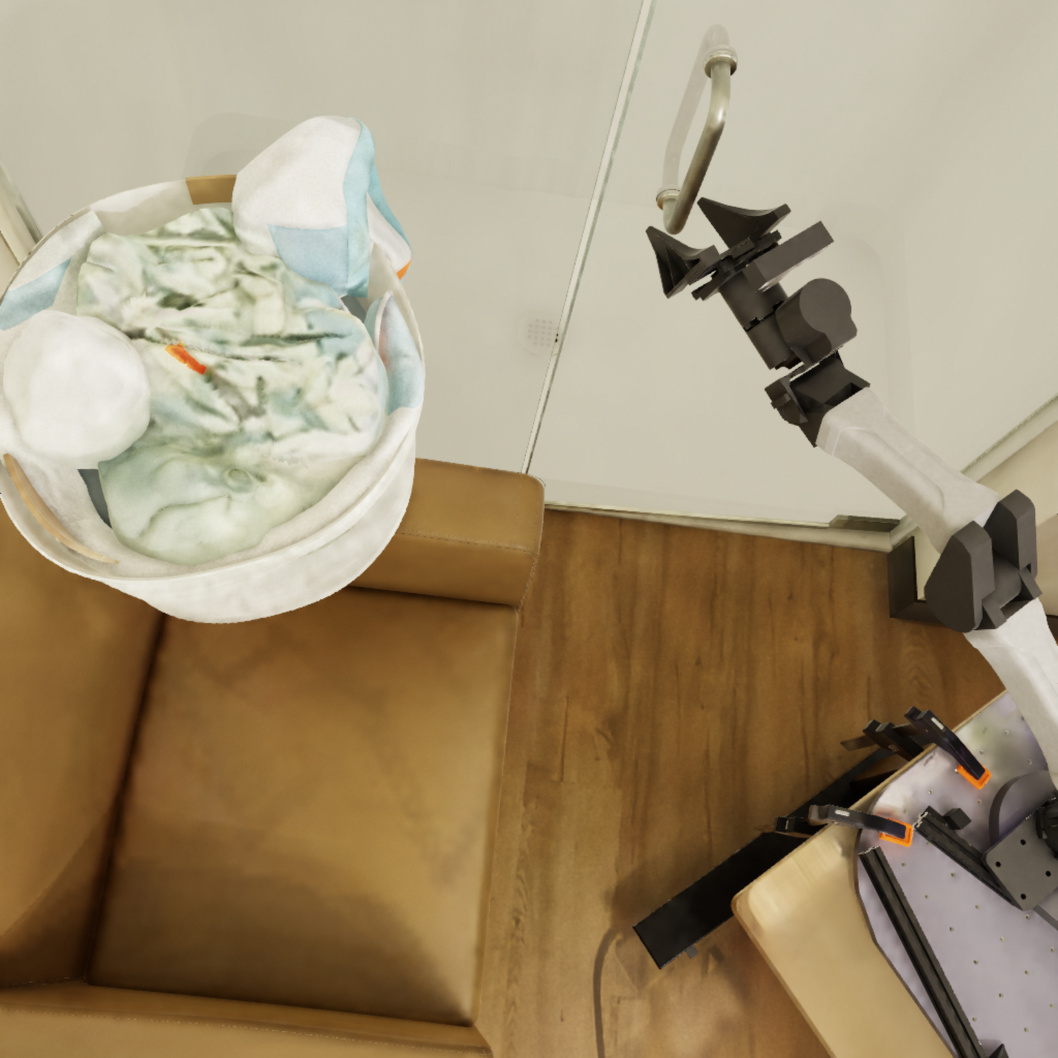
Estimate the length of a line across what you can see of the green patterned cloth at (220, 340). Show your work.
Physical size ~ 31.7 cm
Edges: (188, 213), (269, 531)
Size in pixels = sqrt((269 - 188)**2 + (531 - 213)**2) = 328 px
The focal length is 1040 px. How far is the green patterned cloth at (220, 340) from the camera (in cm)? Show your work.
Depth = focal length * physical size / size in pixels = 1040 * 31.7 / 328 = 100.5 cm
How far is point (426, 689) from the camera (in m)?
1.44
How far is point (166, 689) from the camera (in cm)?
141.9
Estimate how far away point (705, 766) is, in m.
1.95
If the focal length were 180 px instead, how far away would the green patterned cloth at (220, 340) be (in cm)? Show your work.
Depth = focal length * physical size / size in pixels = 180 * 31.7 / 328 = 17.4 cm
